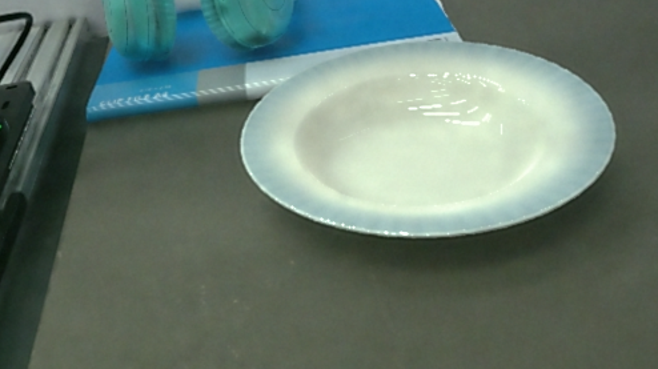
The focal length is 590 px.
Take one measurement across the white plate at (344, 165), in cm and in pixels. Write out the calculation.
Real size ≈ 20.7 cm
Edge pixels: (241, 139), (615, 139)
Apparent size = 615 − 241 = 374 px
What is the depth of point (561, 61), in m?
0.463
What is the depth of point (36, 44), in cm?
65.8
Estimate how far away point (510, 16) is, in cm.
53.9
